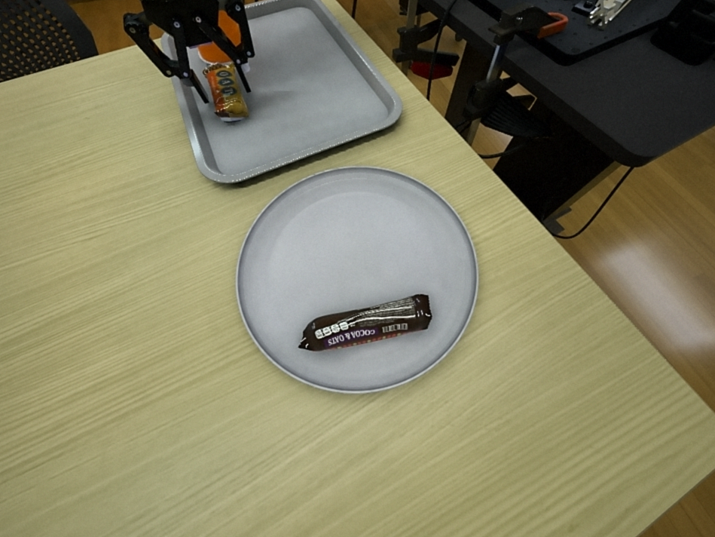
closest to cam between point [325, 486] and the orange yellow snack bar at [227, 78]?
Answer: point [325, 486]
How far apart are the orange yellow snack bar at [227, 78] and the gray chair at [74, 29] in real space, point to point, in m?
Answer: 0.688
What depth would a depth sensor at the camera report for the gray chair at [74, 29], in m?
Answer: 0.655
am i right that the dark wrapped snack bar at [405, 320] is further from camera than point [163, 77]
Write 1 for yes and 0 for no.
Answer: 0
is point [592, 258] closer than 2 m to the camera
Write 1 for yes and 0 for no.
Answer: 1
